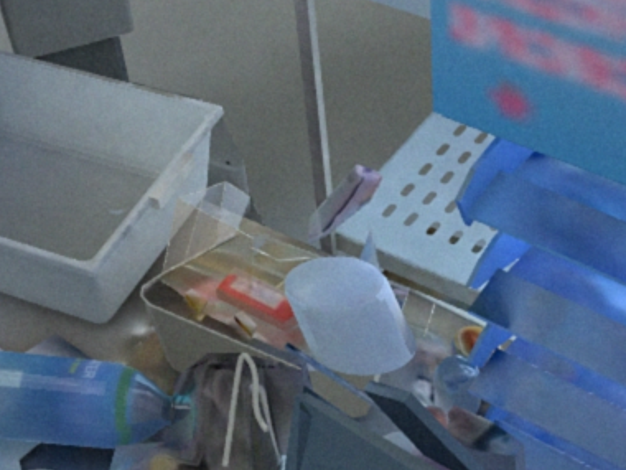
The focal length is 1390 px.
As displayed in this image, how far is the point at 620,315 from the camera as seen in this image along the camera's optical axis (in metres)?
1.157

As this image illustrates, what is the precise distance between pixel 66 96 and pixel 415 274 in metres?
0.480

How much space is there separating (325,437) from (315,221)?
476mm

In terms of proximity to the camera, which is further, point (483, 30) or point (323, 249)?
point (323, 249)

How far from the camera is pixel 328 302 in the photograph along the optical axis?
4.114ft

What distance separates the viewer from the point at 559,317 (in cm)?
113.9

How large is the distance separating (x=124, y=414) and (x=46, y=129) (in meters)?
0.515

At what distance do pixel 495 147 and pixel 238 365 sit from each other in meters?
0.363

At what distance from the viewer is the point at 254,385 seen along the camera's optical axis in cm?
127.9

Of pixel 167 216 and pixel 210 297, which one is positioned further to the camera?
pixel 167 216

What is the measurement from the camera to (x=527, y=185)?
108.9cm

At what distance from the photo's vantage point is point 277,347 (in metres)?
1.332

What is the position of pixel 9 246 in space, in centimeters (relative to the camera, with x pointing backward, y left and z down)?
(-143.4, 31.2, 1.2)

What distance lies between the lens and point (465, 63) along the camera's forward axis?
3.040ft

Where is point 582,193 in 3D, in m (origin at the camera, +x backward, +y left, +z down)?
(-1.106, -0.215, -0.033)

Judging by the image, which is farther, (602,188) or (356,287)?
(356,287)

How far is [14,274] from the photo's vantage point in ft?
4.917
